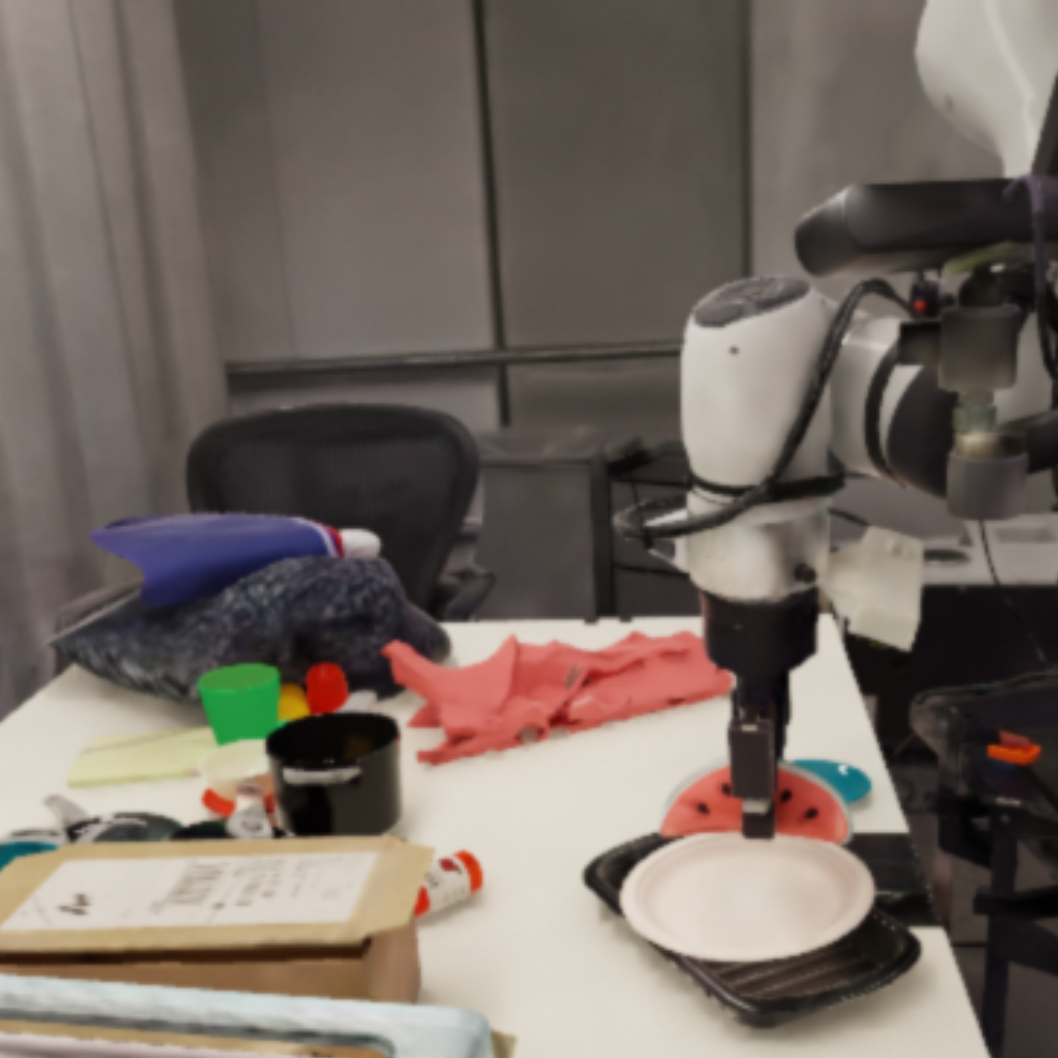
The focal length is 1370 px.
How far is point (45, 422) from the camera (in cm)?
223.0
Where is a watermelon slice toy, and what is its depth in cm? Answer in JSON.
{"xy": [802, 813], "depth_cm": 91.3}
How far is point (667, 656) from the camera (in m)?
1.452
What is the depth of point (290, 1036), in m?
0.532
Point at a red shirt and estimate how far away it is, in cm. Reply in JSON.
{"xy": [472, 720], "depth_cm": 129.9}
